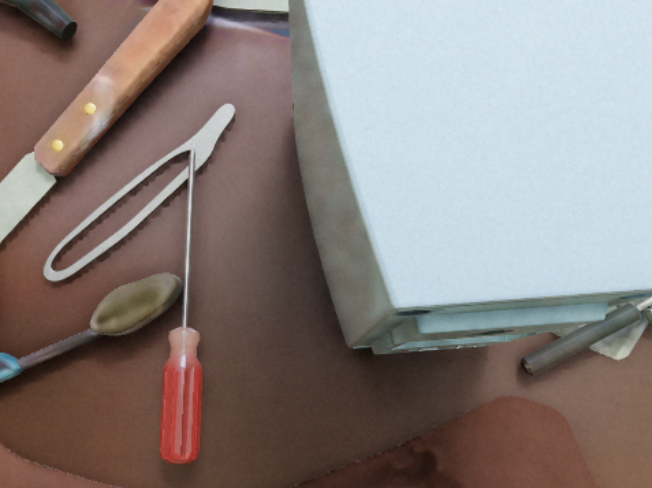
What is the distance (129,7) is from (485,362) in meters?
0.241

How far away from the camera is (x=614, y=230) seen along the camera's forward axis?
149 mm

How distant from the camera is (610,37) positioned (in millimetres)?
158

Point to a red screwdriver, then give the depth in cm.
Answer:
(185,405), 27.3 cm

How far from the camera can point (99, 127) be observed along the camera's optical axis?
0.976 ft

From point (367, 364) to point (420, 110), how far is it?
0.541 ft

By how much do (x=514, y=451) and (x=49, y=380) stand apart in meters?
0.214

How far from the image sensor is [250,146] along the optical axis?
0.311m

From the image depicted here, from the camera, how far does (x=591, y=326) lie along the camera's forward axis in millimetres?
291

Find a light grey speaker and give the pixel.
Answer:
[483, 90]

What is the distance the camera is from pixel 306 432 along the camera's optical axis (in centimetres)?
28.7

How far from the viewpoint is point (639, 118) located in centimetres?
15.5

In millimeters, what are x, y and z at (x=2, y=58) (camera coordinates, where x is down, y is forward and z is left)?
(-89, 315, 158)

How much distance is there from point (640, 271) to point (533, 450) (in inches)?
6.50

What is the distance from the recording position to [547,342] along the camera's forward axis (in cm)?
29.9

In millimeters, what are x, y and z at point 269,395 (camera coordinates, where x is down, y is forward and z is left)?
(70, 289, 26)
